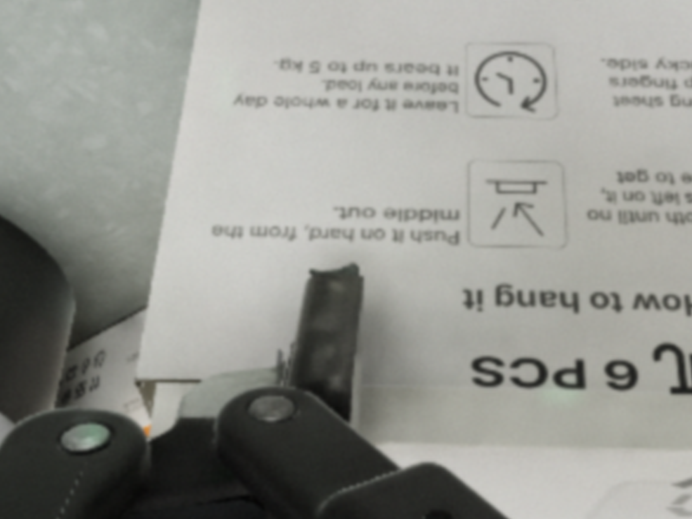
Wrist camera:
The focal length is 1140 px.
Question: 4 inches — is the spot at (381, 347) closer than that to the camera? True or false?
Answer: False.

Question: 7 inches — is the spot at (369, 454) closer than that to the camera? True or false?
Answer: True.

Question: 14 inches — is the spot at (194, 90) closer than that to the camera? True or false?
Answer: True.

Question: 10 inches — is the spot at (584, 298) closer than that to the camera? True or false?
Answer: True.

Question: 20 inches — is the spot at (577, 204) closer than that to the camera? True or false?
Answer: True.

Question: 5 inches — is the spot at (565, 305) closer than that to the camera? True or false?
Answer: False.

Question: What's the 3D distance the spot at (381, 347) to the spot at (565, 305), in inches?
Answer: 1.1

